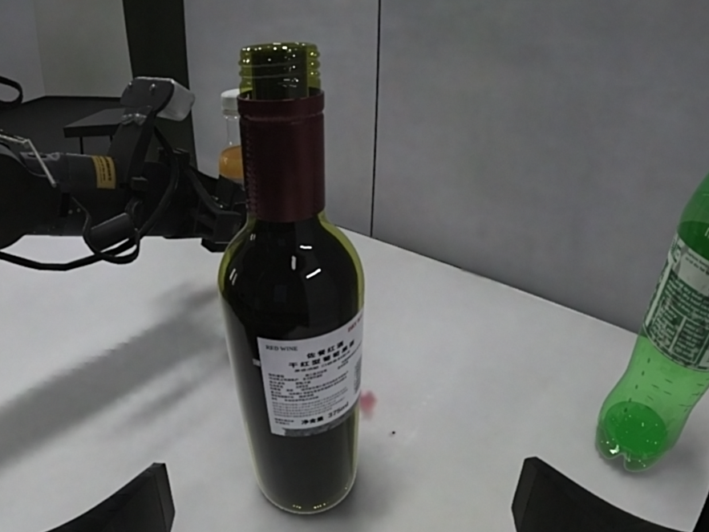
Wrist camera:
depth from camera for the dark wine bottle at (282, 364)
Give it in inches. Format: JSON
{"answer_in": 6.7}

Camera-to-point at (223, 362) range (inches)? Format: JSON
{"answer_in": 13.7}

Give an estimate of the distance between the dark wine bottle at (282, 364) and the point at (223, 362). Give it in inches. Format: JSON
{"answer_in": 7.8}

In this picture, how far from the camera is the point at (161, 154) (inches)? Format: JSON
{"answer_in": 12.4}

